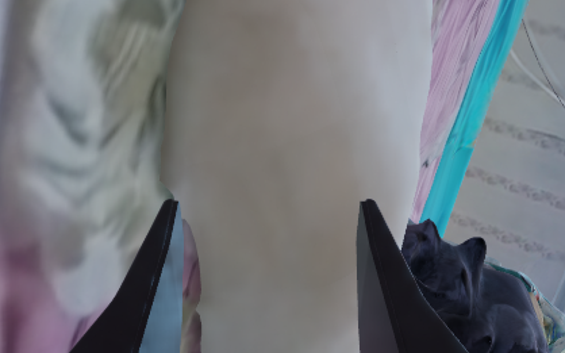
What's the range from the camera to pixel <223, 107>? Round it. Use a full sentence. In this image, the depth of pixel <223, 107> is roughly 20cm.
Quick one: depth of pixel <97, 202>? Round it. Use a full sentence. The camera sees pixel <97, 202> at a depth of 19cm.
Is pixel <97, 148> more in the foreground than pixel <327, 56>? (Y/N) Y
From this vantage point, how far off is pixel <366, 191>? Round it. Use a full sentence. Pixel <366, 191> lies at roughly 26cm from the camera.
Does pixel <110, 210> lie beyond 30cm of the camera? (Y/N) N
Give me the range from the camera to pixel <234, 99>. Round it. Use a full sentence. The range from the camera to pixel <234, 99> is 20cm.
